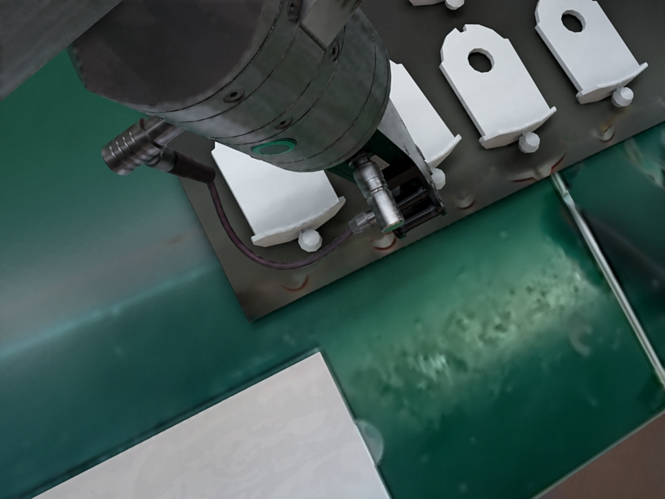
<question>Looking at this photo, what's the depth of the white plastic component near [496, 106] in mm?</question>
<answer>In this image, the depth of the white plastic component near [496, 106] is roughly 365 mm.</answer>
<question>Tell me how far into the scene the spot at [333, 181] sits, measured from the camera. Report lengths in mm.</question>
<answer>The distance between the lens and the spot at [333, 181] is 343 mm.</answer>
<question>Say the depth of the spot at [439, 104]. Report lengths in mm.</question>
<answer>Measured from the camera, the spot at [439, 104] is 369 mm away.</answer>
<question>What's the depth of the spot at [282, 99] in this frame in mm?</question>
<answer>The distance from the camera to the spot at [282, 99] is 130 mm.</answer>
